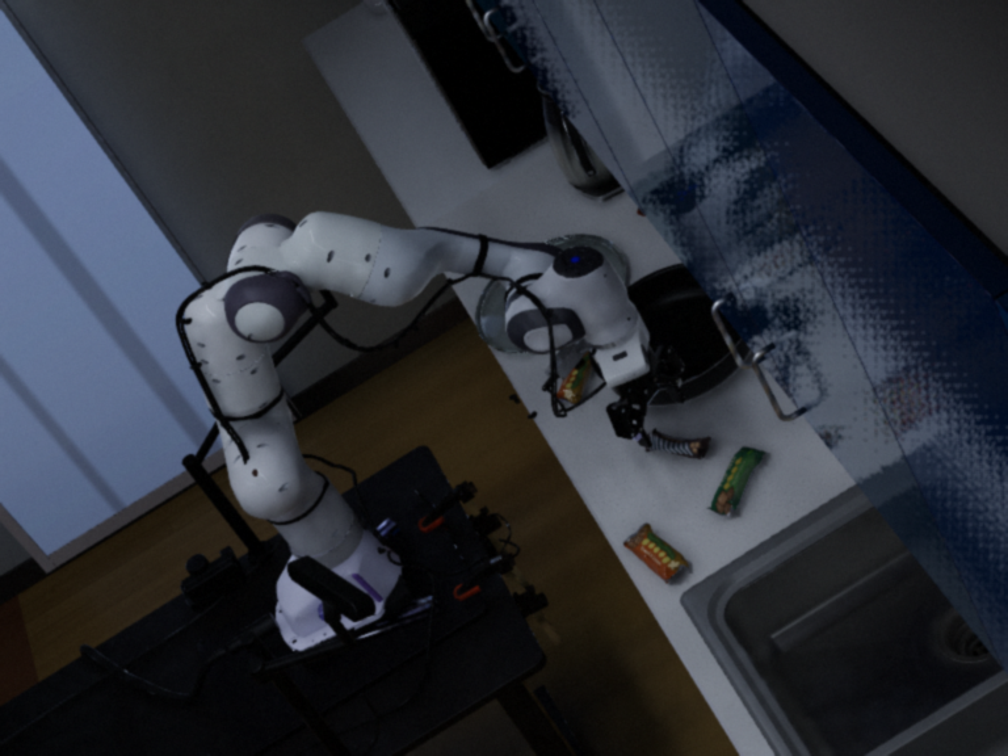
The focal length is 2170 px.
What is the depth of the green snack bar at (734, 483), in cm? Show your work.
True span: about 11.5 cm
Edge pixels: (719, 514), (753, 447)
Span in the image = sqrt((753 - 719)^2 + (514 - 447)^2) = 75 px
Distance = focal length * true span / span in the image = 2170 * 11.5 / 75 = 332.7 cm
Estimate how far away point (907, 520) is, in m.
2.094
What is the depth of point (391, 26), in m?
4.527
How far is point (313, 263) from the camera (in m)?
2.998
